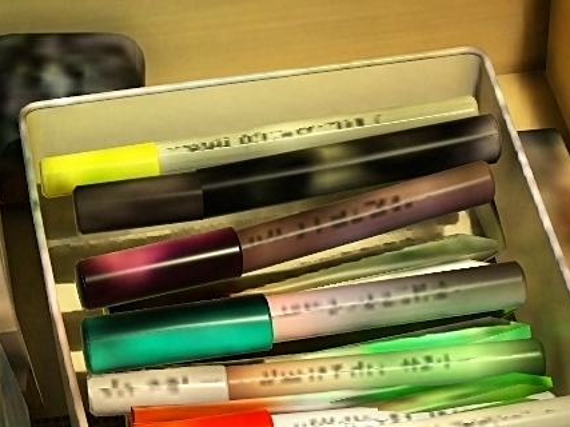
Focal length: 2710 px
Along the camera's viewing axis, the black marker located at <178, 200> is 83.8cm out.
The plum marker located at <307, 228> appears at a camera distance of 82.9cm.
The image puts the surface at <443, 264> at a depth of 85.4cm.
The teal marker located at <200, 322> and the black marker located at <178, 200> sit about 5.3cm from each other.
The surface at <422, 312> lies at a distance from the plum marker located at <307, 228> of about 4.6cm.
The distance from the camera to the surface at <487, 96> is 87.9cm.
